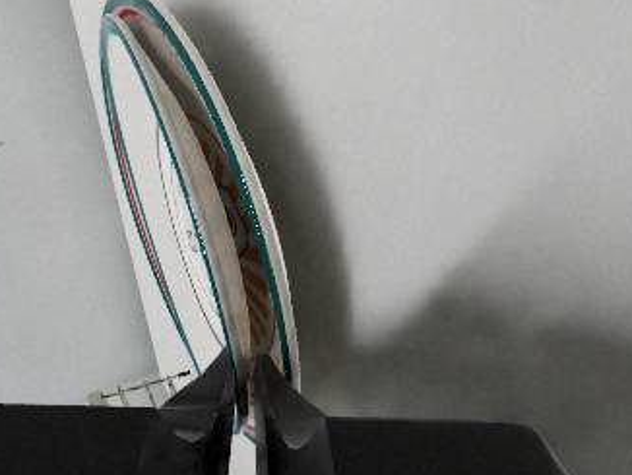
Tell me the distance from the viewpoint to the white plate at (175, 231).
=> approx. 8.9 inches
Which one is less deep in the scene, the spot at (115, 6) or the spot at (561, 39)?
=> the spot at (561, 39)
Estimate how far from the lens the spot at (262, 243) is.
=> approx. 3.7 inches
